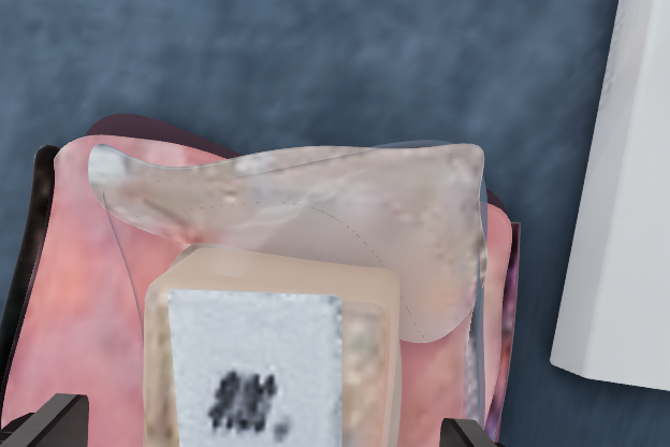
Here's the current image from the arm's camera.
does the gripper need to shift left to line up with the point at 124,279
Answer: Yes.
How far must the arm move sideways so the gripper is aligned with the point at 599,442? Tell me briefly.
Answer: Maybe 0.129 m right.
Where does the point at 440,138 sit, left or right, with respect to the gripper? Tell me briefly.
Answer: Right for the point at 440,138.
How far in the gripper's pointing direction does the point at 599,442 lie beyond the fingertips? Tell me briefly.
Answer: Still 0.078 m.
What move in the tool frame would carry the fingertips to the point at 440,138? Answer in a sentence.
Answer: Shift 0.066 m right, 0.081 m up and 0.081 m forward.
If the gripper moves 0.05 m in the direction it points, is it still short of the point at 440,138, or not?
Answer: Yes.
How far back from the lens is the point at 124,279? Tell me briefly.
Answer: Maybe 0.197 m.
